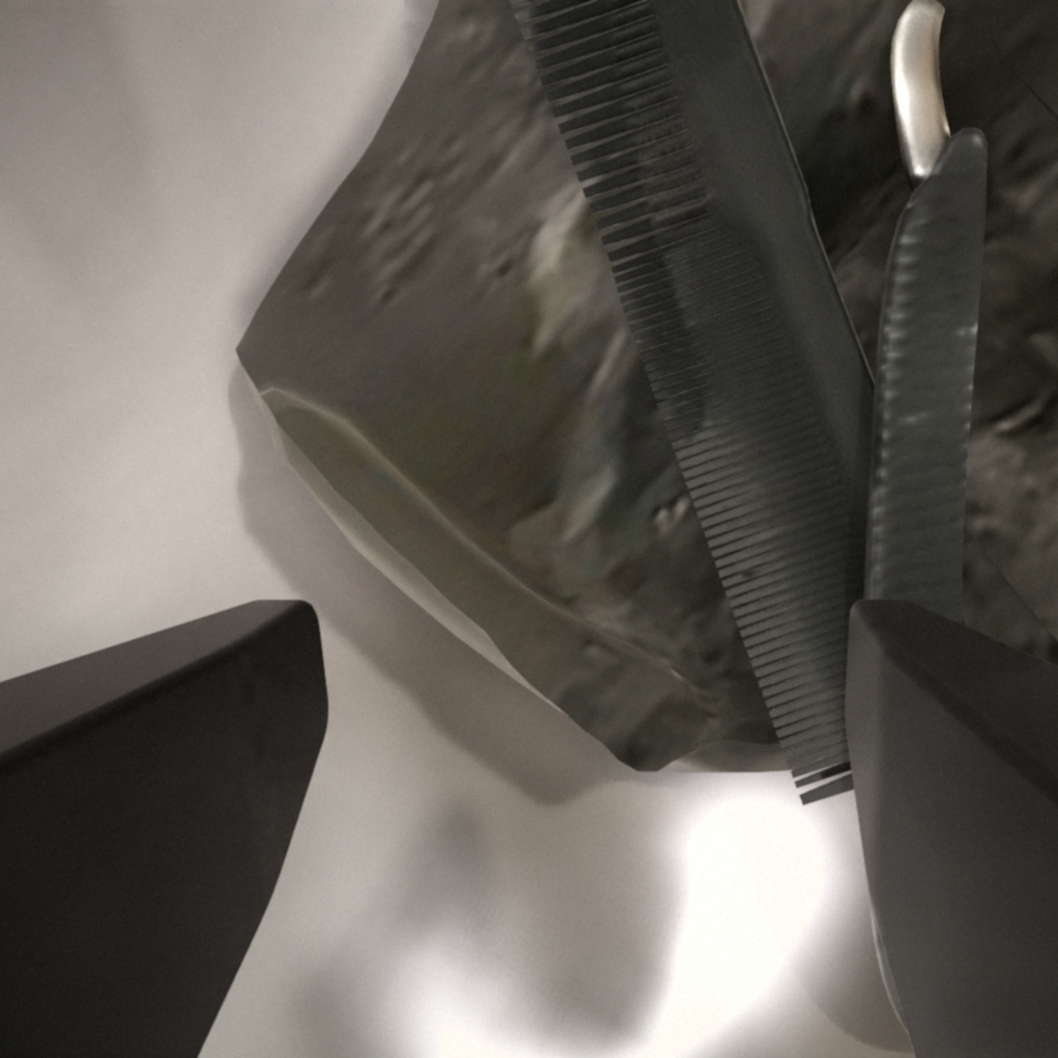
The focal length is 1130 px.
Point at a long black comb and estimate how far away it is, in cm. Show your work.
Position in the image: (734, 295)
Endpoints: (658, 399), (855, 328)
Span in pixels = √((855 - 658)² + (399 - 328)²) = 209 px
Actual span ≈ 3.0 cm
Distance from the camera = focal length · actual span / span in pixels = 1130 · 3.0 / 209 = 16.2 cm
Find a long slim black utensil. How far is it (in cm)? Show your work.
Position in the image: (938, 422)
Endpoints: (881, 308), (978, 313)
Span in pixels = √((978 - 881)² + (313 - 308)²) = 97 px
Actual span ≈ 1.4 cm
Distance from the camera = focal length · actual span / span in pixels = 1130 · 1.4 / 97 = 16.3 cm
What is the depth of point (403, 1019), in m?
0.169
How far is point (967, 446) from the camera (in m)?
0.158
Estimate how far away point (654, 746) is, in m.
0.157
